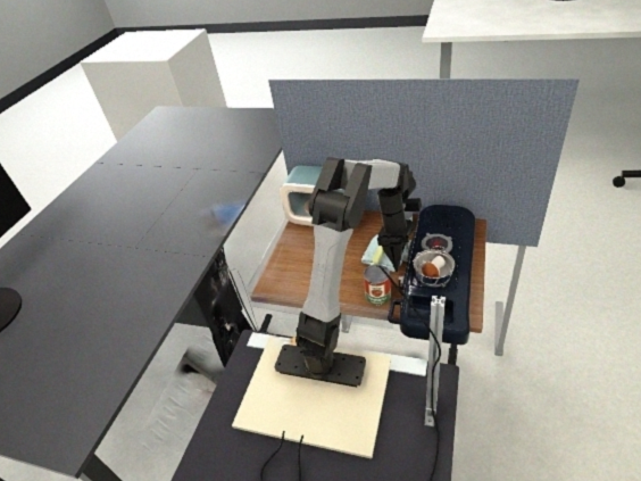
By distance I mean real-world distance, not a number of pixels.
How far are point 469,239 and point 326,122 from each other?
1.664ft

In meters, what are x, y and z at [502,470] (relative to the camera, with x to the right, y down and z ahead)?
(0.584, 0.734, 1.492)

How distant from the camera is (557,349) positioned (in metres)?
1.786

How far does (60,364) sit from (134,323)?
183 millimetres

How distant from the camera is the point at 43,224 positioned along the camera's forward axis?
5.089 feet

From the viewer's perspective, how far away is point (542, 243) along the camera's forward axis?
2208 mm

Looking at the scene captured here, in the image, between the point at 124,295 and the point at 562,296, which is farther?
the point at 562,296

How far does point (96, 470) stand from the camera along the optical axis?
986 millimetres

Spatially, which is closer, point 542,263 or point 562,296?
point 562,296

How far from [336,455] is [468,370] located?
39.36 inches

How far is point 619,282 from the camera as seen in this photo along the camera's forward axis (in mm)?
1984

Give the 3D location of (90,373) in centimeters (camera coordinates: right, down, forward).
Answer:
(-52.9, 30.6, 107.8)

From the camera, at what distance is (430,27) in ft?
8.061

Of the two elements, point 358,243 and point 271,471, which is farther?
point 358,243

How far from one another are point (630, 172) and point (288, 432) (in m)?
2.283

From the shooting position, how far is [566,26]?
2242 mm

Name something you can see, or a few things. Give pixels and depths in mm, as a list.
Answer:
- silver pot (433, 254): 1197 mm

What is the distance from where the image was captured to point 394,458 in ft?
2.968
